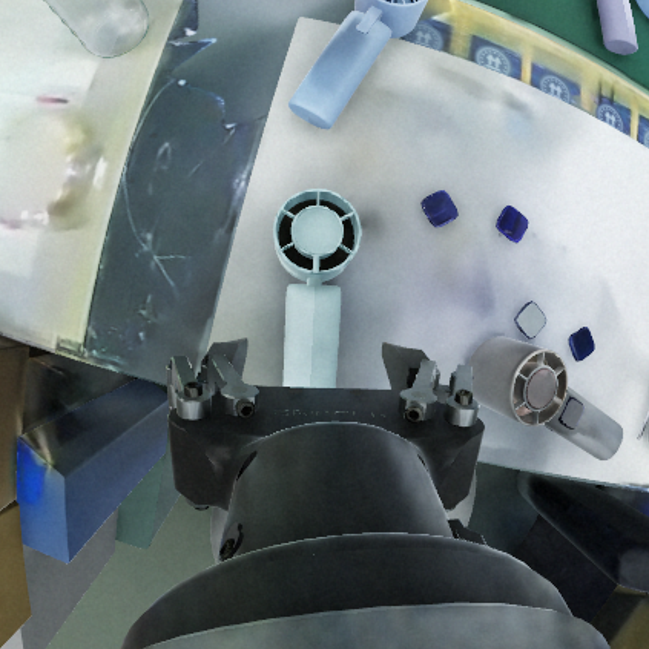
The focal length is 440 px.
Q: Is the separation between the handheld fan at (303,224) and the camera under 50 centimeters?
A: Yes.
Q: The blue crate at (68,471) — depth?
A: It's 34.8 centimeters away.
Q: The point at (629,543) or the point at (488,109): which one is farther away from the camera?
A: That's the point at (629,543).
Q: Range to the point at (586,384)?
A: 33.0 centimeters.
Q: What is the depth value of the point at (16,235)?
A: 29.4 centimeters or so.
